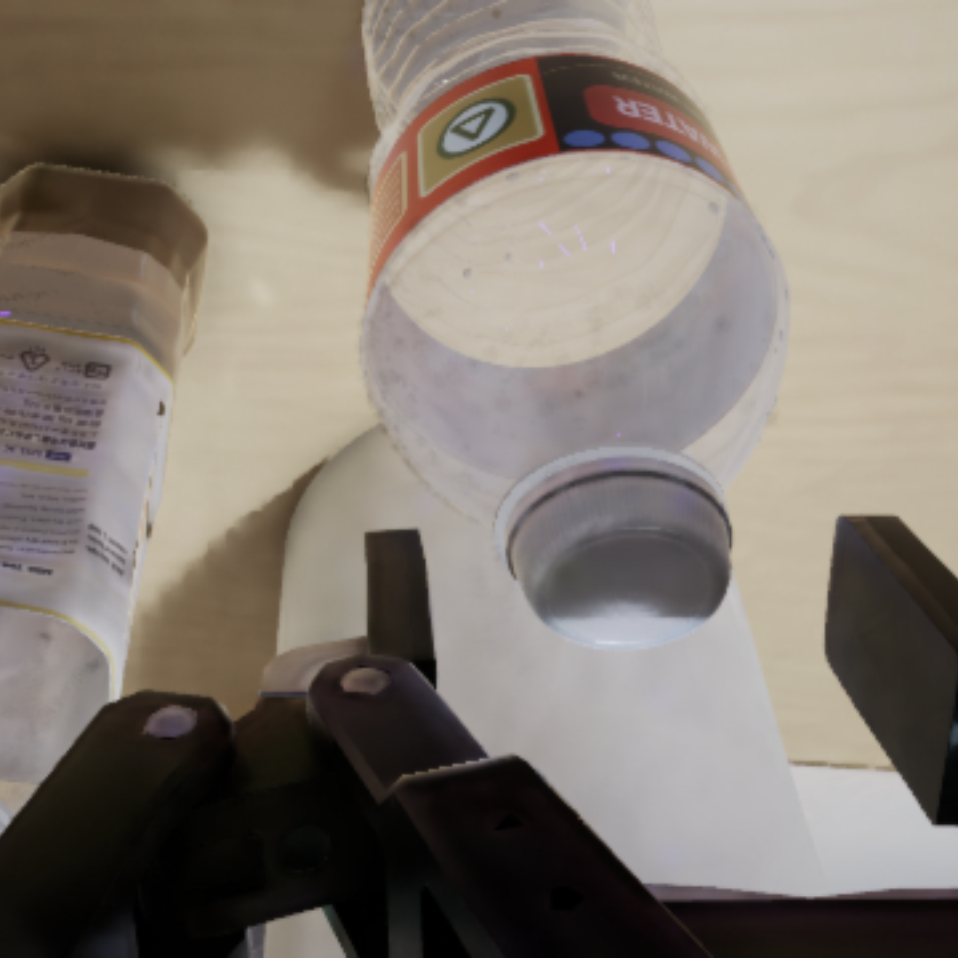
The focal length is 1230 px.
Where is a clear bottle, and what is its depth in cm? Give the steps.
Position in the image: (562, 307)
Opposite edges: (367, 286), (790, 286)
Size in pixels = 790 - 367 = 423 px
True size ≈ 6.3 cm
Distance = focal length × true size / size in pixels = 1230 × 6.3 / 423 = 18.3 cm
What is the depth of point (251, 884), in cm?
11.7
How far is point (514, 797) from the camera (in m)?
0.095
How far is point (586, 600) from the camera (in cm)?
16.1
